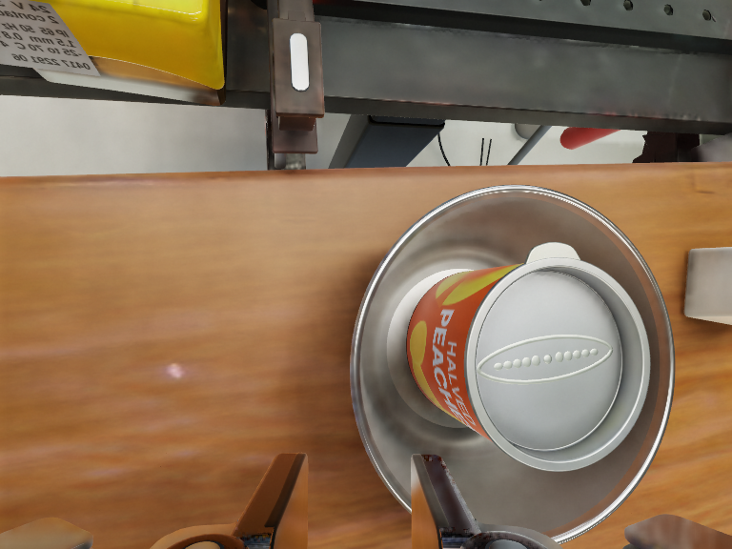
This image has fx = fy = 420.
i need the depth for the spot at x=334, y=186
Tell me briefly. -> The spot at x=334, y=186 has a depth from the camera of 0.178m.
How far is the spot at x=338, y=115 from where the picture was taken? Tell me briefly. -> The depth of the spot at x=338, y=115 is 1.016m.
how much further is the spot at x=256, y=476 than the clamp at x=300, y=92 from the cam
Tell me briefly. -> Compared with the clamp at x=300, y=92, the spot at x=256, y=476 is farther from the lens by 0.026m.
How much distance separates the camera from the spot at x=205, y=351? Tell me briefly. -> The spot at x=205, y=351 sits 0.163m from the camera.
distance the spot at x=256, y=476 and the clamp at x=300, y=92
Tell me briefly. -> The segment joining the spot at x=256, y=476 and the clamp at x=300, y=92 has a length of 0.142m.
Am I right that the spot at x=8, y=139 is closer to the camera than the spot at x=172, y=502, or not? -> no
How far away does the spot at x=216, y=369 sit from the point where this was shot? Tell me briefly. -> Measured from the camera, the spot at x=216, y=369 is 0.163m away.
